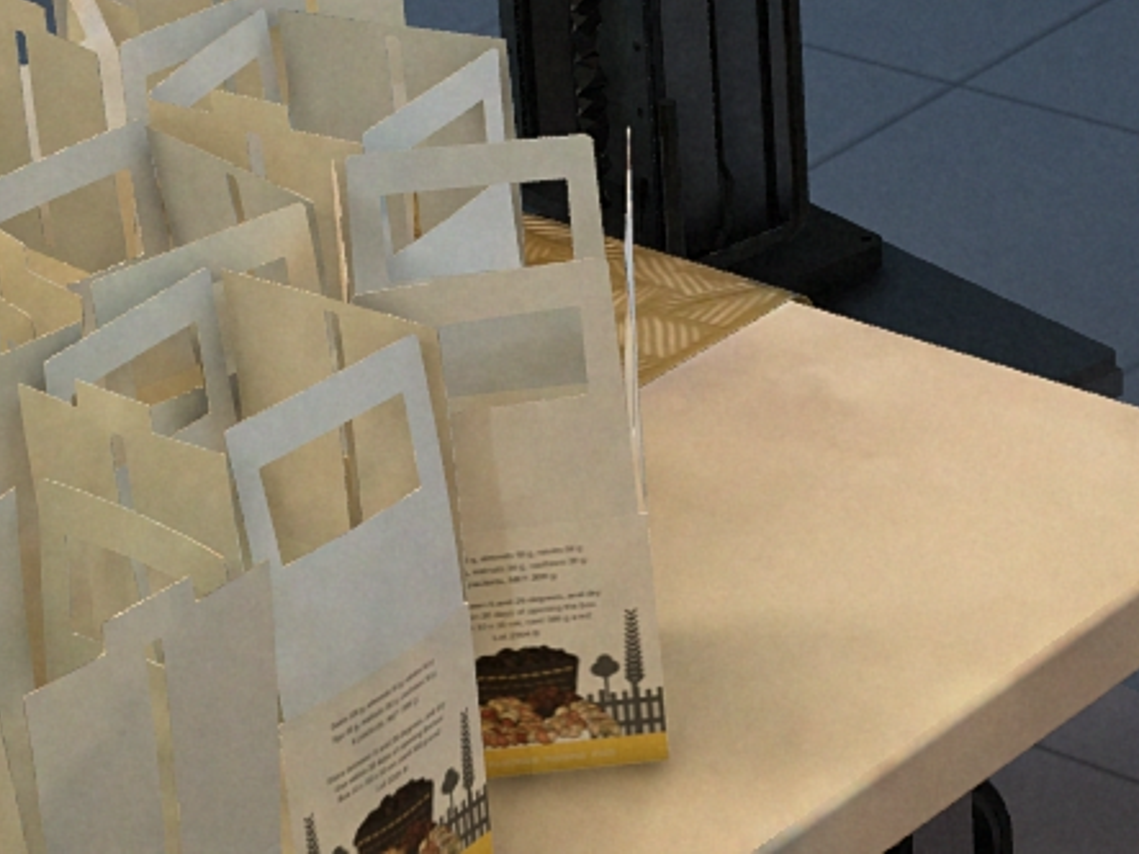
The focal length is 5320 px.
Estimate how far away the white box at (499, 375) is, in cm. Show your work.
Actual size ≈ 22.8 cm
Edge pixels: (479, 144), (535, 774)
Apparent size = √((535 − 479)² + (774 − 144)²) = 632 px
Distance = focal length × actual size ÷ apparent size = 5320 × 22.8 ÷ 632 = 191.9 cm
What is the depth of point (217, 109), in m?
1.963
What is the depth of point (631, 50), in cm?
288.4
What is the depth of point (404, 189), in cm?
192.9
